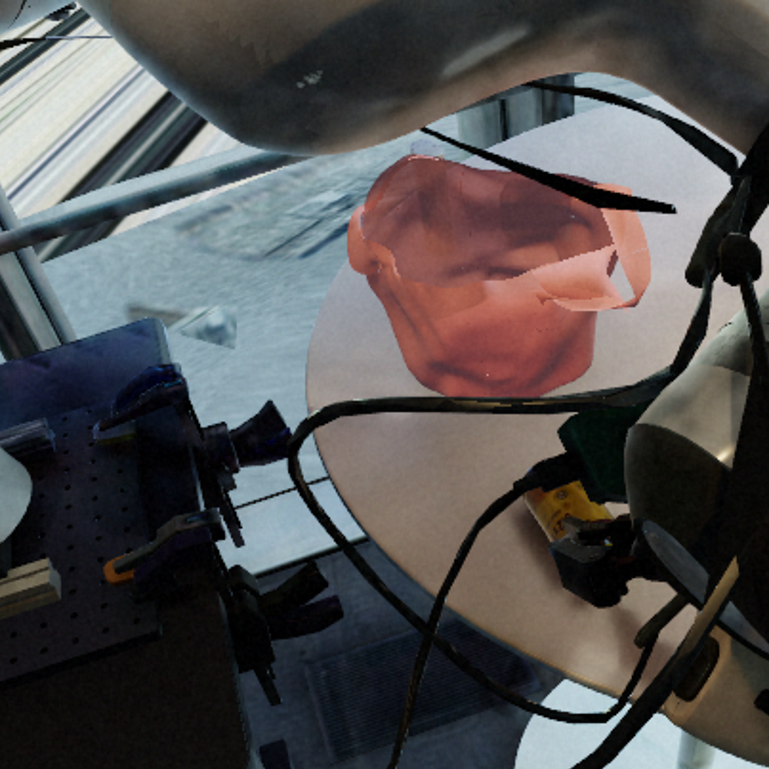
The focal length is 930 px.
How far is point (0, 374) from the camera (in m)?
1.036
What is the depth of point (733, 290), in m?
0.895
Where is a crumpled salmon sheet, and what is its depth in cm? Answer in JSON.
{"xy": [430, 210], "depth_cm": 86.8}
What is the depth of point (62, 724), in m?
0.702
